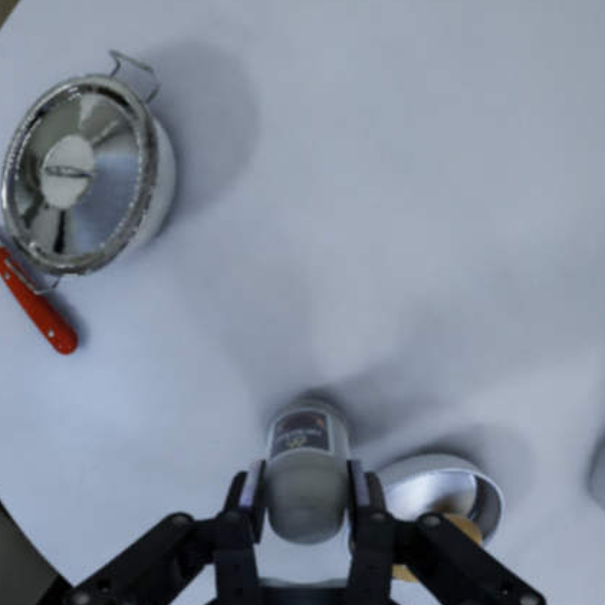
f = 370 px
1. Is the fork at pixel (38, 311) at a distance of less than 9 centimetres from the tips of the gripper fingers? (yes/no)
No.
2. What translation of the gripper, in its own frame, lands the fingertips on the low steel pot at pixel (153, 209)?
7.3 centimetres left, 12.2 centimetres up and 1.8 centimetres forward.
